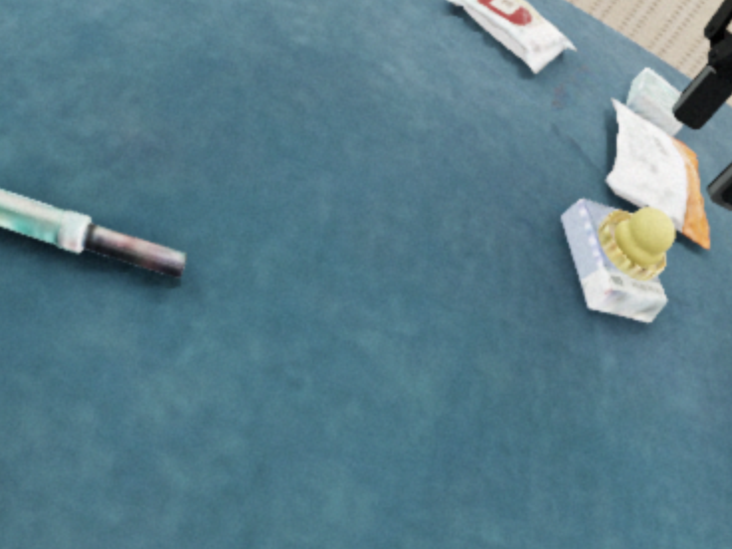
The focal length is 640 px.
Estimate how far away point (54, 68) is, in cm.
29.3
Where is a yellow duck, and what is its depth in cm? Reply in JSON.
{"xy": [647, 247], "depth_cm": 35.8}
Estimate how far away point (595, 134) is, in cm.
51.0
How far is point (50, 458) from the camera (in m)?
0.189
